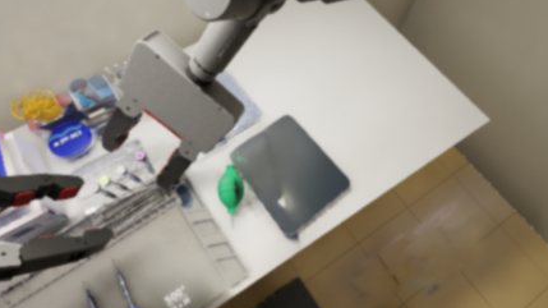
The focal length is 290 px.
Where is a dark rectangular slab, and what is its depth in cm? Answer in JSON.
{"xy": [311, 183], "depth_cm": 66.0}
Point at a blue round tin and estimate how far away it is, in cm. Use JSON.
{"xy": [76, 134], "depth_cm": 67.7}
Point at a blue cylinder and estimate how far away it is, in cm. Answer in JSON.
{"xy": [78, 86], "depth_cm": 65.5}
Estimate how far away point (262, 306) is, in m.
0.974
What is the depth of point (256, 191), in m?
0.651
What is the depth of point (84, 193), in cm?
64.2
